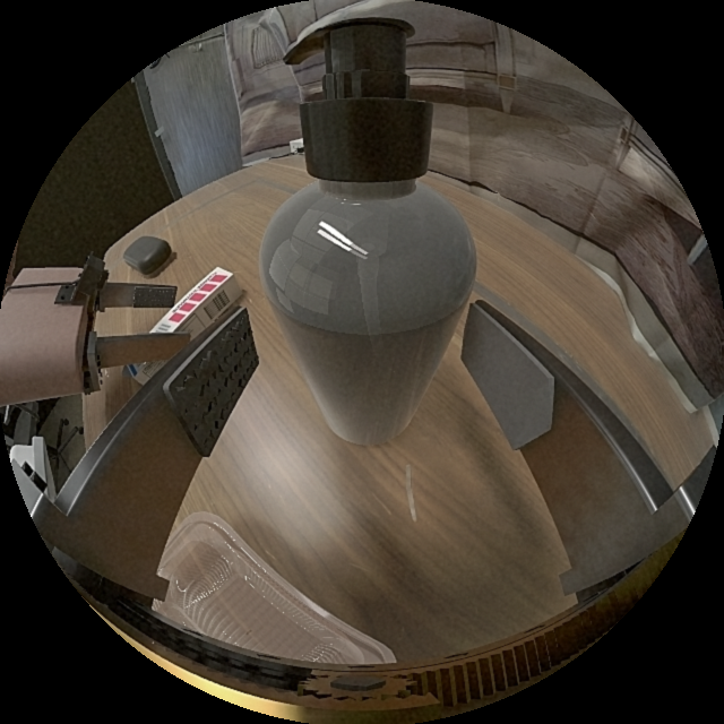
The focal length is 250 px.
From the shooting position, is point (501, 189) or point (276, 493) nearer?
point (276, 493)

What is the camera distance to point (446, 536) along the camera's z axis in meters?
0.133

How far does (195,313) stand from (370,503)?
0.734ft

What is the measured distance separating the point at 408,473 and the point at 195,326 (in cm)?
23.1

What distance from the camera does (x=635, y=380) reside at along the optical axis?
0.592 ft

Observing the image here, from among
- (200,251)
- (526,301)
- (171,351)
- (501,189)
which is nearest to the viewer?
(171,351)

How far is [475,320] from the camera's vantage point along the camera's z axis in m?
0.081

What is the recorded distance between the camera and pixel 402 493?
0.150 meters

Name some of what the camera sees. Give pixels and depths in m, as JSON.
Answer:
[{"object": "dark glasses case", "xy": [147, 260], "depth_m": 0.264}, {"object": "dispenser bottle", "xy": [373, 329], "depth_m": 0.056}]

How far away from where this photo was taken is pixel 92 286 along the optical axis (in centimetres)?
10.7

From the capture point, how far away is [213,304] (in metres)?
0.218

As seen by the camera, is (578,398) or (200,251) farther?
(200,251)

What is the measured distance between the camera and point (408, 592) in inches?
4.46

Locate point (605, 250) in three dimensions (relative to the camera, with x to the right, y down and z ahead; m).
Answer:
(0.415, -0.190, 0.253)

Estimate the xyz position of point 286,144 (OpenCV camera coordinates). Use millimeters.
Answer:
(-259, -750, 611)

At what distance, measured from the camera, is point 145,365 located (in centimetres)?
17.1

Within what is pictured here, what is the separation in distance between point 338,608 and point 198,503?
0.411 ft

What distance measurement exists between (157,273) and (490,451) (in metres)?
0.487
